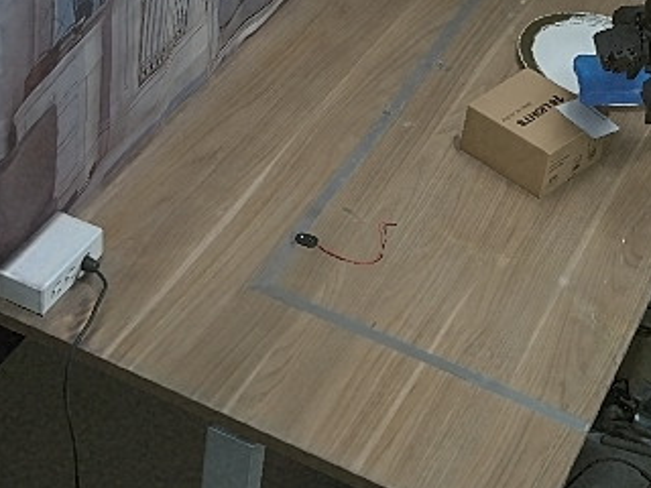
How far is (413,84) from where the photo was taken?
2.400m

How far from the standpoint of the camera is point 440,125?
232.7 cm

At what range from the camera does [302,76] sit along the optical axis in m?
2.381

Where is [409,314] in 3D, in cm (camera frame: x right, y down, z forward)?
(11.1, 9.2, 200.6)

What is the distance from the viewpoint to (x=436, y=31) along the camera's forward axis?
252.2 centimetres

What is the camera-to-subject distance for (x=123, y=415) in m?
2.965

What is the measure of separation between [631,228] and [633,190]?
9.1cm

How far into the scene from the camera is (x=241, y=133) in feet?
7.396

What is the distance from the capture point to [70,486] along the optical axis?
2821 millimetres

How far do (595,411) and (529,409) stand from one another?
8.3 centimetres

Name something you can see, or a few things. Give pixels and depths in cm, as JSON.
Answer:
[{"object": "brown cardboard box", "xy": [503, 118], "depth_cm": 220.6}, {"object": "white power outlet box", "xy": [51, 245], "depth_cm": 195.5}]

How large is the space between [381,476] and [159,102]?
69.0cm

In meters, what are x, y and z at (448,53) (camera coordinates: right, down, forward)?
(0.200, -0.309, 2.476)

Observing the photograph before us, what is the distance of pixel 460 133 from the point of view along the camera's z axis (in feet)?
7.604

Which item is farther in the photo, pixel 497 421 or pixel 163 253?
pixel 163 253

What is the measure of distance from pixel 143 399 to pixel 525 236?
111.0 centimetres
